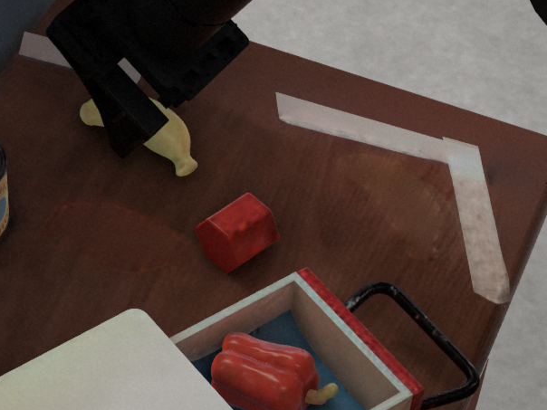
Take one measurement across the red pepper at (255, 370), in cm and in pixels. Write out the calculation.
Real size ≈ 6.2 cm
Endpoints: (221, 351), (314, 404)
Size in pixels = sqrt((314 - 221)^2 + (404 - 351)^2) = 107 px
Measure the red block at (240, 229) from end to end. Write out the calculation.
Real size ≈ 5.4 cm
Endpoints: (204, 254), (270, 210)
Size in pixels = sqrt((270 - 204)^2 + (254 - 210)^2) = 79 px
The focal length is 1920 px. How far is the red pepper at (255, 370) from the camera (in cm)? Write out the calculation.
Depth = focal length * real size / size in pixels = 1920 * 6.2 / 107 = 111.3 cm
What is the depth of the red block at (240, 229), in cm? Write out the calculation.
Depth = focal length * real size / size in pixels = 1920 * 5.4 / 79 = 131.2 cm
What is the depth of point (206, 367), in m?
1.150
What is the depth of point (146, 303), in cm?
125.4
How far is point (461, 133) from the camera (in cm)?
136.0
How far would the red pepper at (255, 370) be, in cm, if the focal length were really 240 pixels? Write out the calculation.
Depth = focal length * real size / size in pixels = 240 * 6.2 / 107 = 13.9 cm
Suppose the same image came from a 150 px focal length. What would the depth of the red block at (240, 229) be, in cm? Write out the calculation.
Depth = focal length * real size / size in pixels = 150 * 5.4 / 79 = 10.3 cm
